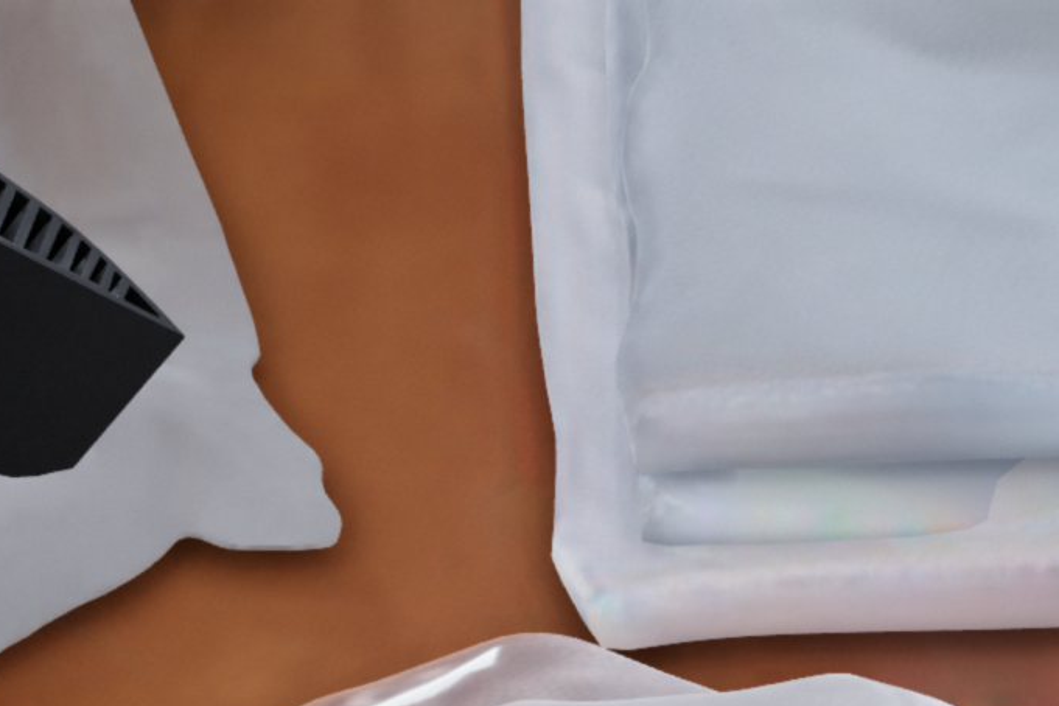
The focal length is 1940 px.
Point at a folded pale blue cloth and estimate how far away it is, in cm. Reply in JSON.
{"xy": [887, 510], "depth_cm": 39.7}
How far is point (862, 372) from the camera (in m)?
0.397
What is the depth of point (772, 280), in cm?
42.3
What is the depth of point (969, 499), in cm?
40.1
